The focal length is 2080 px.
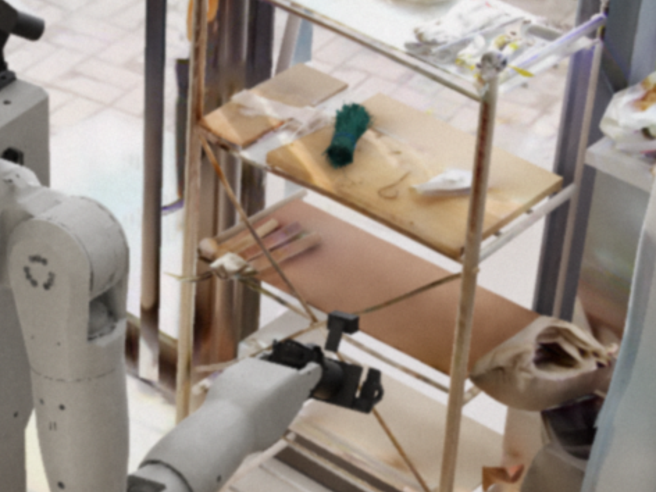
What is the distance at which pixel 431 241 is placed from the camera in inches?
127.82

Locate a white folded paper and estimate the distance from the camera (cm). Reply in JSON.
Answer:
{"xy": [457, 179], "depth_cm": 334.9}

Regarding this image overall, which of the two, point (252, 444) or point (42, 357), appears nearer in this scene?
point (42, 357)

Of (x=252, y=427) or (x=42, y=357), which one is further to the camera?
(x=252, y=427)

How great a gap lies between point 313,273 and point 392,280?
5.48 inches

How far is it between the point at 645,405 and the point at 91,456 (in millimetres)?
903

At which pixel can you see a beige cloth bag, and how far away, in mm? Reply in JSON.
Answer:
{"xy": [545, 348], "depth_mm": 3256}

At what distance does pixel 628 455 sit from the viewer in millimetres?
3072

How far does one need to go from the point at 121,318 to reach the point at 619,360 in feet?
2.749

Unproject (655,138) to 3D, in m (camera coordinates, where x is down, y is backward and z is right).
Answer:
(-0.164, -3.165, 0.498)

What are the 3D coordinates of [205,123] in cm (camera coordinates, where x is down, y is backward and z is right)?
(-20.7, -349.4, -20.7)

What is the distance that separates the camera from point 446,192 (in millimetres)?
3344

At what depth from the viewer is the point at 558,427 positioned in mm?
3200

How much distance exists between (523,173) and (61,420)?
1.167 metres

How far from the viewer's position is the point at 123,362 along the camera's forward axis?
250.9cm

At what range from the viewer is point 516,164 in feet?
11.254

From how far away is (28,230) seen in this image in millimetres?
2409

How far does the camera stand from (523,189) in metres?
3.366

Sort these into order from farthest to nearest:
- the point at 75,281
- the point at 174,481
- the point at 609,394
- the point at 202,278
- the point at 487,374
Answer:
1. the point at 202,278
2. the point at 487,374
3. the point at 609,394
4. the point at 174,481
5. the point at 75,281
